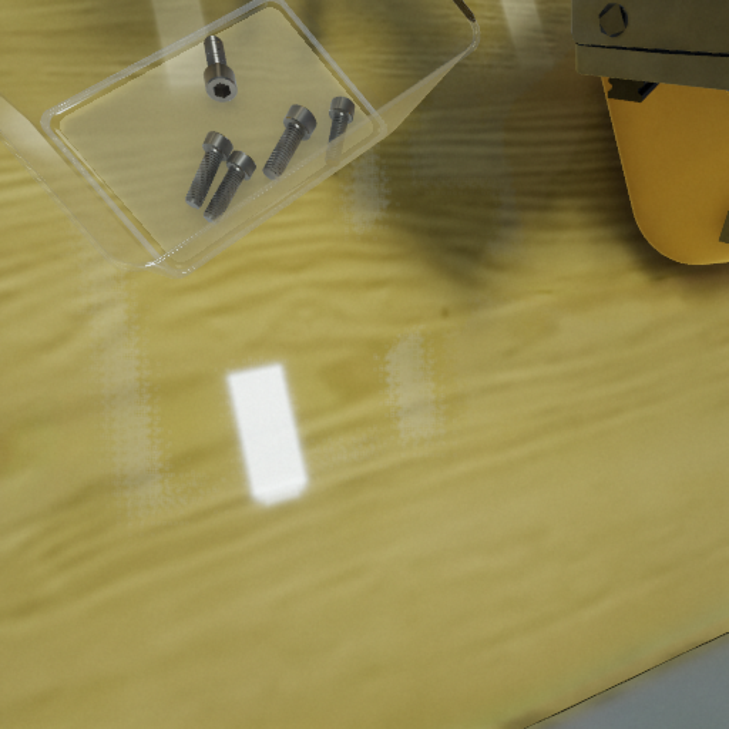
Input: If I drew a straight line from the spot at (x=610, y=42) to the dark grey bolt located at (x=217, y=61), how long would it be (cm)? Digits only.
Output: 14
Input: distance the spot at (x=682, y=133) and the spot at (x=721, y=101)
Report lengths in cm. Digits only.
Output: 2
Input: If you measured straight from the spot at (x=588, y=0) to the spot at (x=659, y=238) with a ruler, what would you get (cm)? Digits only.
Output: 16
